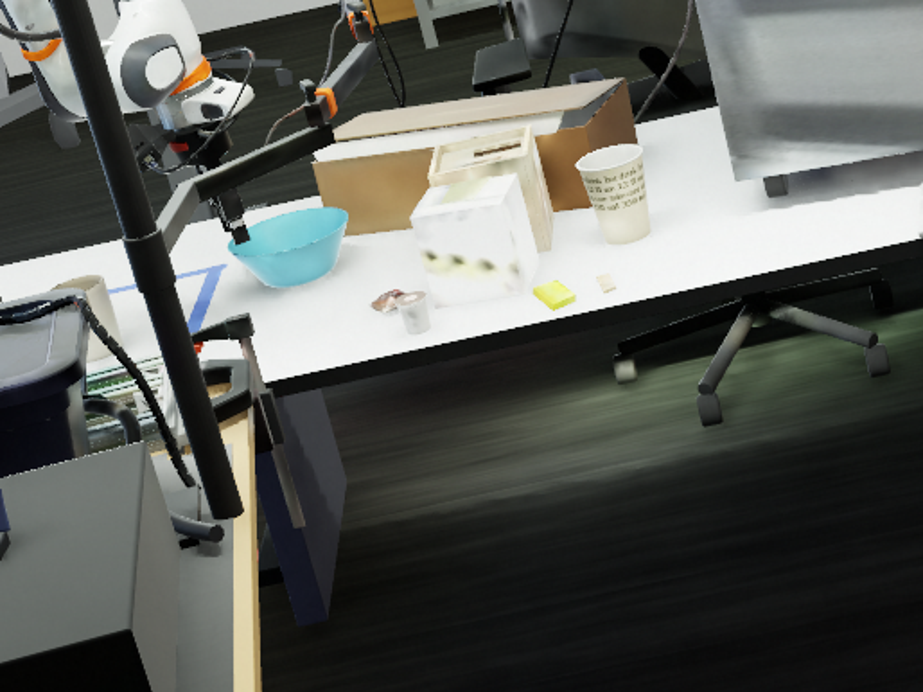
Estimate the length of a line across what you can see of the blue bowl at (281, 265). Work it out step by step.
True span ≈ 14.7 cm
Edge pixels: (244, 265), (344, 231)
Span in pixels = √((344 - 244)² + (265 - 231)²) = 106 px
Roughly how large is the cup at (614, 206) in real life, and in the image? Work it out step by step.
True span ≈ 13.7 cm
Edge pixels: (608, 147), (619, 244)
Span in pixels = √((619 - 608)² + (244 - 147)²) = 98 px
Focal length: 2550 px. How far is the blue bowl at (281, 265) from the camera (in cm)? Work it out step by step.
Depth = focal length · true span / span in pixels = 2550 · 14.7 / 106 = 353.6 cm
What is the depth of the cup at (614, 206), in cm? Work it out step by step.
Depth = focal length · true span / span in pixels = 2550 · 13.7 / 98 = 356.5 cm
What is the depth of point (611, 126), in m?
3.672
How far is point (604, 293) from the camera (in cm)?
329.4
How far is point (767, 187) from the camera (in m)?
3.471
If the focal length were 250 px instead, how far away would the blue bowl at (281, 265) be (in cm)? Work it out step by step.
Depth = focal length · true span / span in pixels = 250 · 14.7 / 106 = 34.7 cm
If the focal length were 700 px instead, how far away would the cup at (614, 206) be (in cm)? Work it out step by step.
Depth = focal length · true span / span in pixels = 700 · 13.7 / 98 = 97.9 cm
